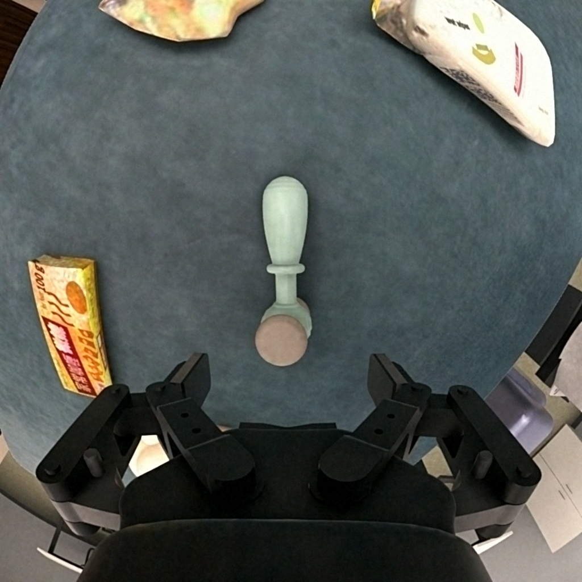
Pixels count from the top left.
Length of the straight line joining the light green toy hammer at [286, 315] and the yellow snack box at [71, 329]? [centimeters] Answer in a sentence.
From the light green toy hammer at [286, 315] to the yellow snack box at [71, 329] it is 20.9 cm.
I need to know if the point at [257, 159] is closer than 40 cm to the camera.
Yep.
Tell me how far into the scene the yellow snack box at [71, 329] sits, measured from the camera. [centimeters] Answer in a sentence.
The distance from the camera to the yellow snack box at [71, 329] is 21.3 cm.
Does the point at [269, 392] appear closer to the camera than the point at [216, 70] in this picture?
Nope.
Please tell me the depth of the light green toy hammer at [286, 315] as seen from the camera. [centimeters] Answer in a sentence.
Seen from the camera, the light green toy hammer at [286, 315] lies at a depth of 17.6 cm.
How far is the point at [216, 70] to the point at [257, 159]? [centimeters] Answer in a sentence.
Measured in 3D, the distance from the point at [216, 70] to the point at [257, 159] is 8.1 cm.
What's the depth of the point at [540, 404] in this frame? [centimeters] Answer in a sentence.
The estimated depth of the point at [540, 404] from the camera is 42.0 cm.
